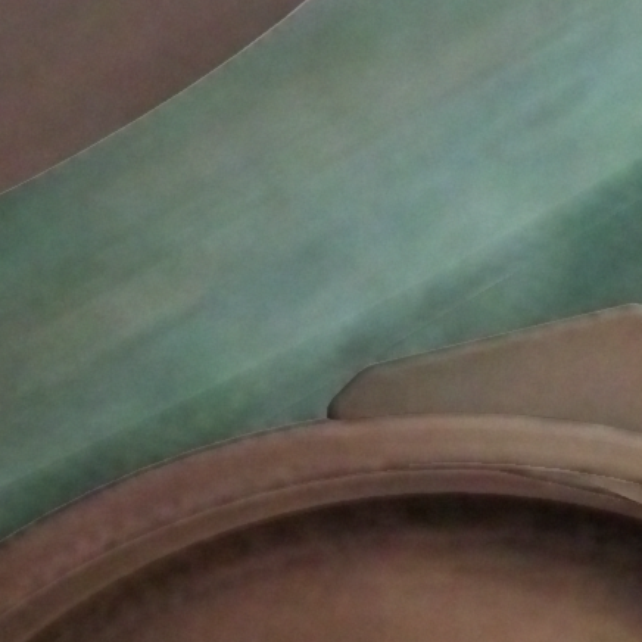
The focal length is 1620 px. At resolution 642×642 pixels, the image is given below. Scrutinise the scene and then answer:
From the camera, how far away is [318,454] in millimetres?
64

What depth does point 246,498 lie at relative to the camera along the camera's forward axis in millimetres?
65

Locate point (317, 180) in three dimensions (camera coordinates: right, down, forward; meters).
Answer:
(0.000, -0.008, 0.091)

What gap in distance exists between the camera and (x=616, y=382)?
63 millimetres

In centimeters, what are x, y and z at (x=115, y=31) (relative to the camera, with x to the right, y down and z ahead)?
(-0.4, -0.6, 3.3)

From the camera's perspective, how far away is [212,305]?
100mm

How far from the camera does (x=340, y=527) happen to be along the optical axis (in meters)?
0.072

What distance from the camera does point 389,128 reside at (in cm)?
9.0

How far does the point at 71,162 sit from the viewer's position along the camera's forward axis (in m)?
0.076

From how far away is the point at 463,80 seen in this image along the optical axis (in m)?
0.089

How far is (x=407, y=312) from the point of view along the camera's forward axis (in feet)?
0.386
